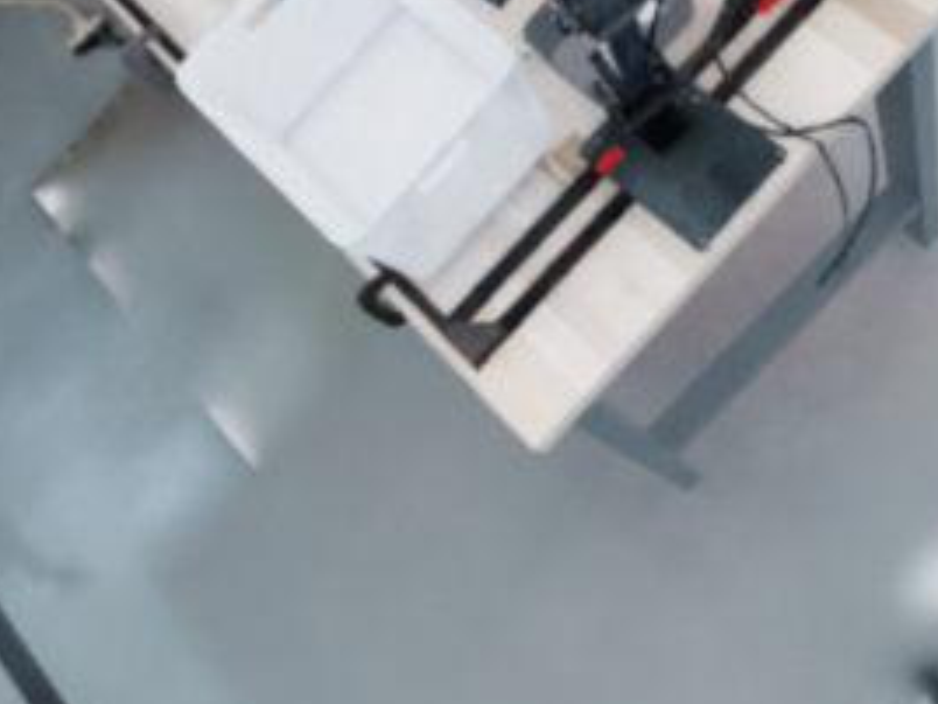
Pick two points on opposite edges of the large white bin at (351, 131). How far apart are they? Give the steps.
True size: about 30.3 cm
Opposite edges: (284, 193), (456, 4)
Apparent size = sqrt((456 - 284)^2 + (193 - 4)^2) = 256 px
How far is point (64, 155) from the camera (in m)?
2.903
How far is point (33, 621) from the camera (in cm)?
257.6
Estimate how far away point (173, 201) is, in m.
2.753
